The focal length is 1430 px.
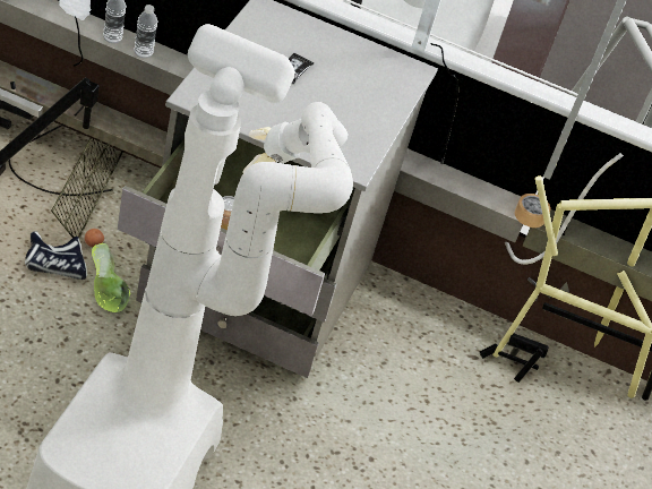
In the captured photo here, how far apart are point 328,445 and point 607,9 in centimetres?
183.4

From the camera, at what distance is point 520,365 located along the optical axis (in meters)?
4.59

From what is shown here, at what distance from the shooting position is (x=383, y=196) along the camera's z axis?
427.0 centimetres

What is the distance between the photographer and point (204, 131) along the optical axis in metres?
3.16

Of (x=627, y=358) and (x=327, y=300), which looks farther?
(x=627, y=358)

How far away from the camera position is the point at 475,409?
4.42 metres

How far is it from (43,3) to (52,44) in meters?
0.13

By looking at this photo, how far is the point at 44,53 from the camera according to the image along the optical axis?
475.1cm

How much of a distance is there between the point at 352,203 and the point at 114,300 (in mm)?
955

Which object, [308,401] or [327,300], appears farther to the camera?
[308,401]

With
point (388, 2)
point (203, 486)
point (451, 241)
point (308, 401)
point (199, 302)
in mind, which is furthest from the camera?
point (388, 2)

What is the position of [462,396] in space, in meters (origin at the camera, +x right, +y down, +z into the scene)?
(0.423, 0.472, 4.446)

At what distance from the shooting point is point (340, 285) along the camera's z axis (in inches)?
164.47

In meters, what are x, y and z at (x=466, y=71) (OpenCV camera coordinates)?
(0.408, -0.500, 4.148)

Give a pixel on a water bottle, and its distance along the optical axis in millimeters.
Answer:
(146, 28), 4467 millimeters

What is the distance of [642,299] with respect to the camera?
14.564 feet

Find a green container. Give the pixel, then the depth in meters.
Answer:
(116,292), 4.377 meters

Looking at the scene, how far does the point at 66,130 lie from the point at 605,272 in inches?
74.39

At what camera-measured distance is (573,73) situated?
16.831 ft
